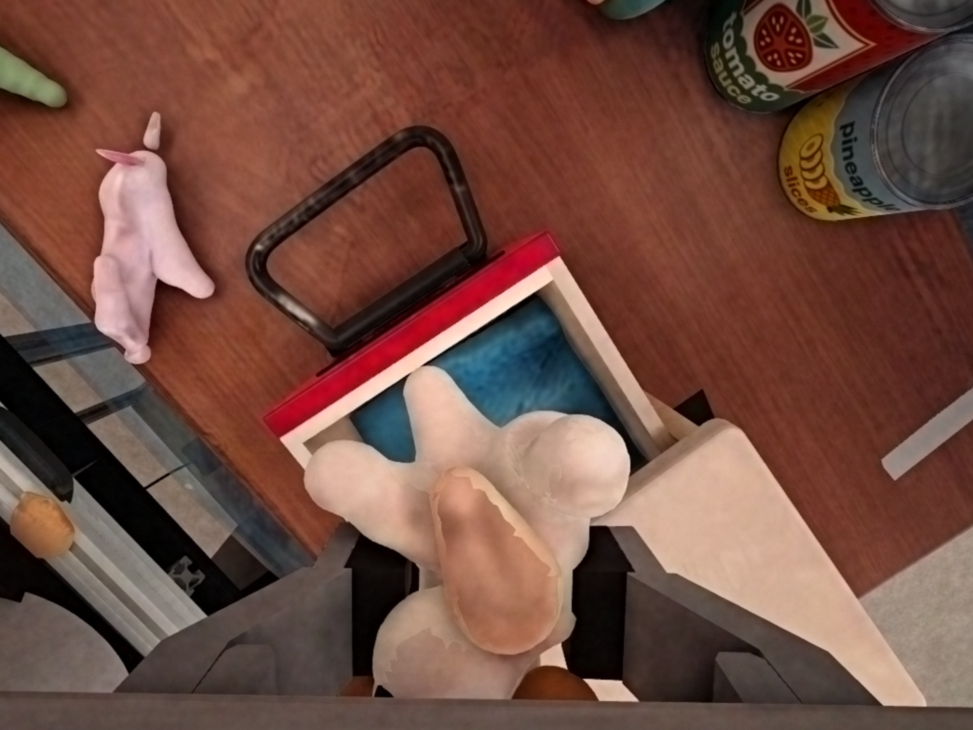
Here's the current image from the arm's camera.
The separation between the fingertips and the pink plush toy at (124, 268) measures 8.2 inches.
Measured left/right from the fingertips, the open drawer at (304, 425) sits 2.3 inches left.
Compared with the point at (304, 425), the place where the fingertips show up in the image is lower.
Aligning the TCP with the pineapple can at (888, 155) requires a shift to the right.
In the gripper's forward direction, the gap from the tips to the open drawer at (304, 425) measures 2.4 inches.
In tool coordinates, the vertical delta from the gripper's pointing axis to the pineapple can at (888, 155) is 4.3 inches up.
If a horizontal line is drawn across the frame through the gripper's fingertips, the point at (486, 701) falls below it.
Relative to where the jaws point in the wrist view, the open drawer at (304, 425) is 0.4 inches up.
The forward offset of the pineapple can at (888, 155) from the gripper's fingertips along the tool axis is 3.9 inches.
